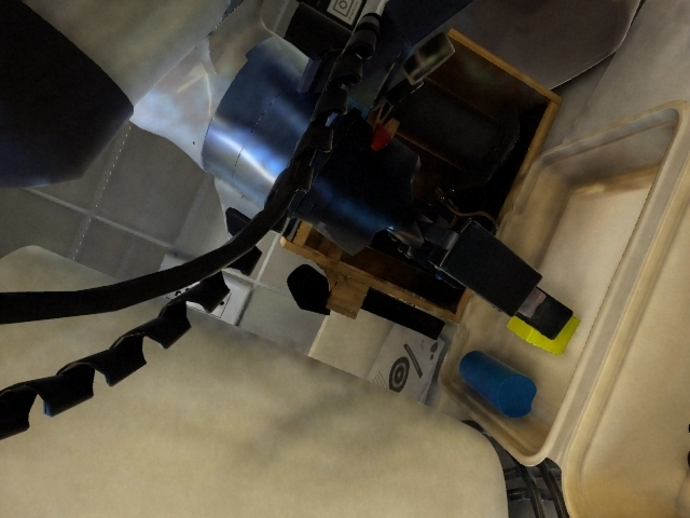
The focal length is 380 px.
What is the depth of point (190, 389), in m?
0.167
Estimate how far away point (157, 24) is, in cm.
11.6
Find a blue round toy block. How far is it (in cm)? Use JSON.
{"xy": [499, 381], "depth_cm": 26.3}
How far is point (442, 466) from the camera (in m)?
0.197
